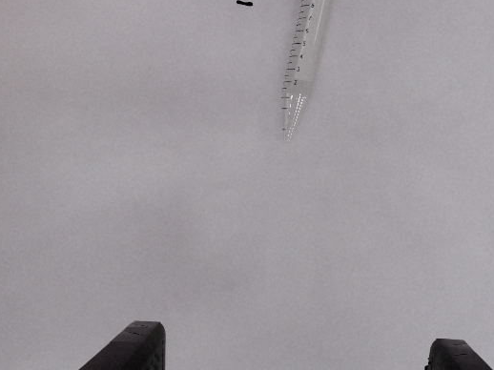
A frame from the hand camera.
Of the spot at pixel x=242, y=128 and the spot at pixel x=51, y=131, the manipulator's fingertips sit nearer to the spot at pixel x=242, y=128.
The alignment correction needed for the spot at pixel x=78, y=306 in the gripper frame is 104 mm left and 86 mm down.
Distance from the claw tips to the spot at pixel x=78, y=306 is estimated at 216 mm.
